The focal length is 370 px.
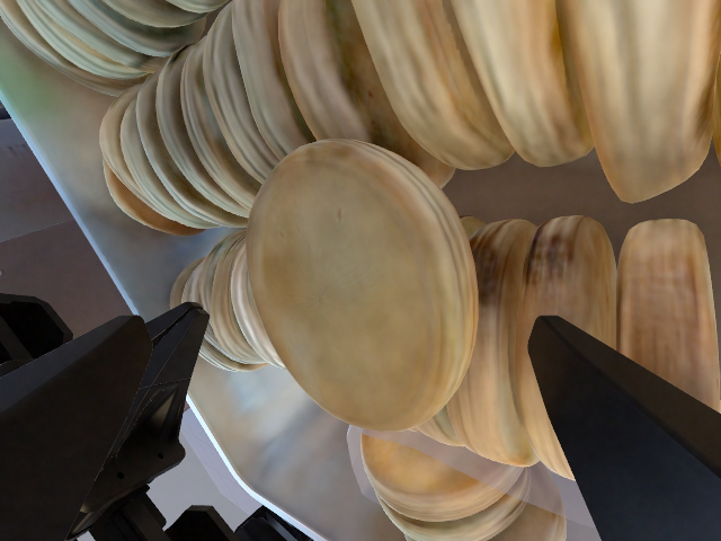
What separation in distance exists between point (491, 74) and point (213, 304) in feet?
0.620

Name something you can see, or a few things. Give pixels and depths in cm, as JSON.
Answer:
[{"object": "loose cookie", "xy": [368, 311], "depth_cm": 10.5}]

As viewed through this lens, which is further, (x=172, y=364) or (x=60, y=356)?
(x=172, y=364)

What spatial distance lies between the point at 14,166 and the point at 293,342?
4.120ft

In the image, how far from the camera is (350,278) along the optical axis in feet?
0.350

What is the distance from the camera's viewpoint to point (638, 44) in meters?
0.069

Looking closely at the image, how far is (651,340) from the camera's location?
0.093 m

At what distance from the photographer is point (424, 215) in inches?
3.47

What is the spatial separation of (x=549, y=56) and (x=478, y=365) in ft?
0.278

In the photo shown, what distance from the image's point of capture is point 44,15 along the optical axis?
0.205 metres

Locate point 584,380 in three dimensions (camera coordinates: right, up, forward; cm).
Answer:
(3.9, -1.9, 6.4)

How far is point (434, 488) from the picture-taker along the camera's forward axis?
0.179m

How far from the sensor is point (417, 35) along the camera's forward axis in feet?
0.294

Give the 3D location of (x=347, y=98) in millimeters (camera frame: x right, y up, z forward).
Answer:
(-4, 52, 111)

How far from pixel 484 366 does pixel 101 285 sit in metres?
0.895

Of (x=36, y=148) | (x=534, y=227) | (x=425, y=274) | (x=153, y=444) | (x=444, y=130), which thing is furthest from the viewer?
(x=36, y=148)

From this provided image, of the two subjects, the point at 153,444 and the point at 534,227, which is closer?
the point at 534,227

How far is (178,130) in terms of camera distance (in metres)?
0.182
